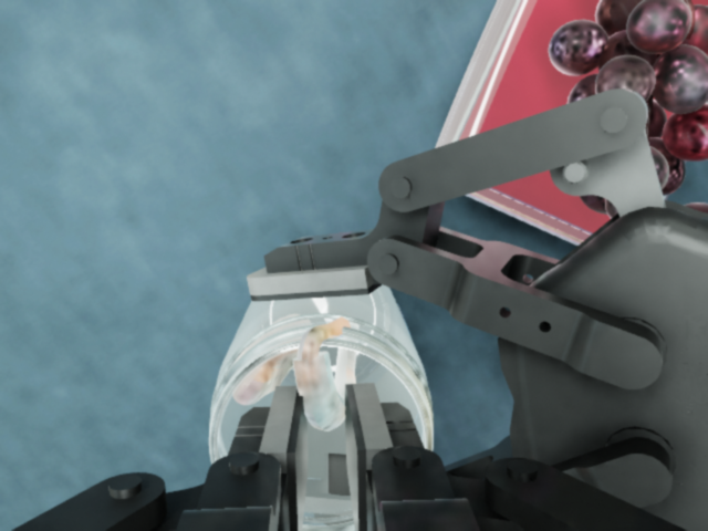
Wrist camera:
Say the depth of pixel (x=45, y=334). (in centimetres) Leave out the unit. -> 26.3
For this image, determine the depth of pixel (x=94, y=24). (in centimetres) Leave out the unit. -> 24.3
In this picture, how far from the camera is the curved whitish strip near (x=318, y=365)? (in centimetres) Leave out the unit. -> 14.7
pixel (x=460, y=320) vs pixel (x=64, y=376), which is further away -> pixel (x=64, y=376)
